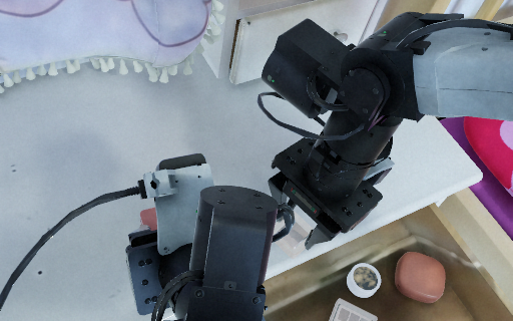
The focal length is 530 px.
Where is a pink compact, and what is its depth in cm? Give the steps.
Location: (415, 284)
Edge pixels: (395, 269), (444, 285)
Size in pixels = sqrt((444 - 395)**2 + (285 - 269)**2) = 52 px
True size ~ 7.1 cm
Depth = focal length * true size / size in pixels = 530 * 7.1 / 52 = 72.4 cm
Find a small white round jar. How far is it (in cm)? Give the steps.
Location: (351, 281)
Edge pixels: (351, 292), (375, 268)
Size in pixels = sqrt((375 - 351)**2 + (292 - 268)**2) = 34 px
True size ~ 4.9 cm
Depth = focal length * true size / size in pixels = 530 * 4.9 / 34 = 76.4 cm
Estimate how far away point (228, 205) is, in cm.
36.3
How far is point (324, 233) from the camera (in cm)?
52.3
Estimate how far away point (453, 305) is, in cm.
78.0
